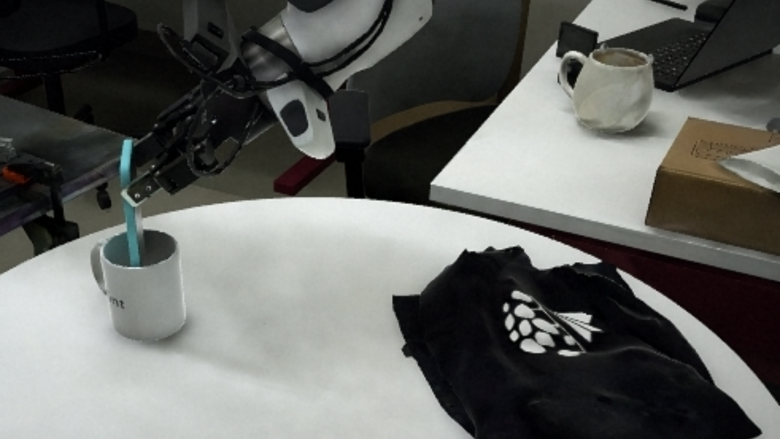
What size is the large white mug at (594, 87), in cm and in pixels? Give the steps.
True span: about 14.5 cm
Endpoints: (562, 87), (654, 87)
Span in pixels = 654 - 562 = 92 px
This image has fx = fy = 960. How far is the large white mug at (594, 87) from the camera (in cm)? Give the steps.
Depth = focal length * true span / span in pixels = 960 * 14.5 / 92 = 151.3 cm
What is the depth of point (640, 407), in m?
0.857
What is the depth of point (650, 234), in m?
1.208
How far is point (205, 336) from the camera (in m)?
1.043
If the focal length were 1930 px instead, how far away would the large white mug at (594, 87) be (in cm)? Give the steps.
Depth = focal length * true span / span in pixels = 1930 * 14.5 / 92 = 304.2 cm
